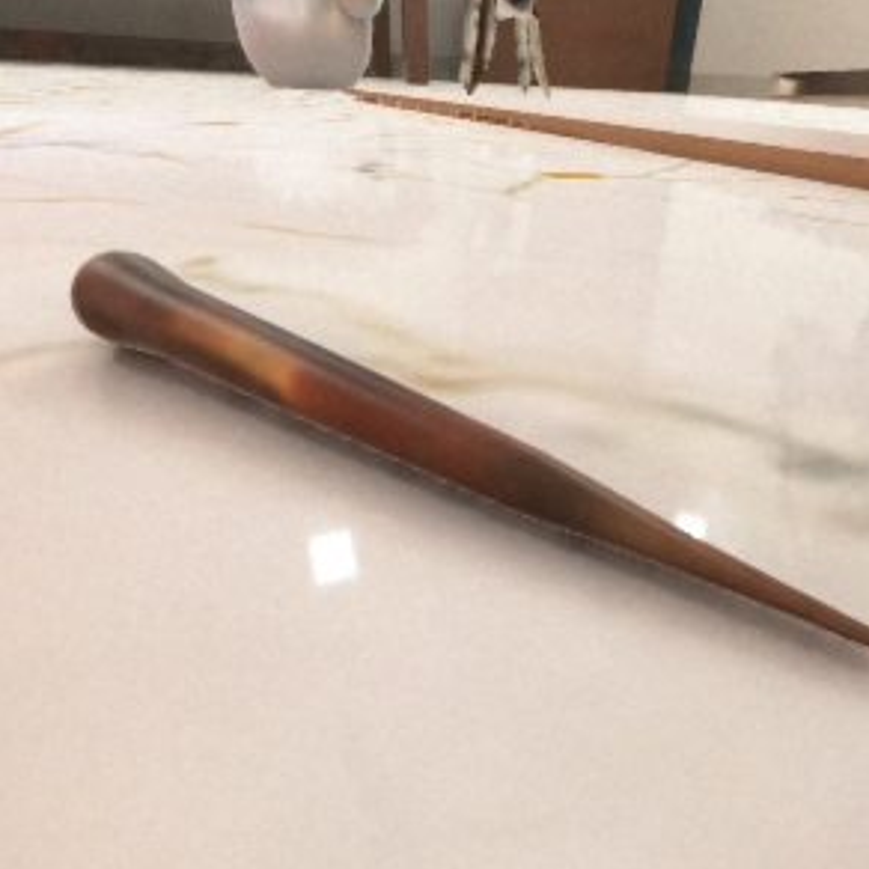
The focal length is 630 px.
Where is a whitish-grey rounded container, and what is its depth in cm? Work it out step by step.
Location: (278, 31)
Endpoints: (235, 15), (371, 20)
Size in the image = sqrt((371 - 235)^2 + (20 - 15)^2) = 136 px
Physical size ≈ 20.2 cm
Depth = focal length * physical size / size in the image = 630 * 20.2 / 136 = 93.6 cm
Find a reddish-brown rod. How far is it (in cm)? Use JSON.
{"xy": [260, 355], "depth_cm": 7.6}
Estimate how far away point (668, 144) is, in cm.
39.3
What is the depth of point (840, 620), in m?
0.051
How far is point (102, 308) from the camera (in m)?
0.088
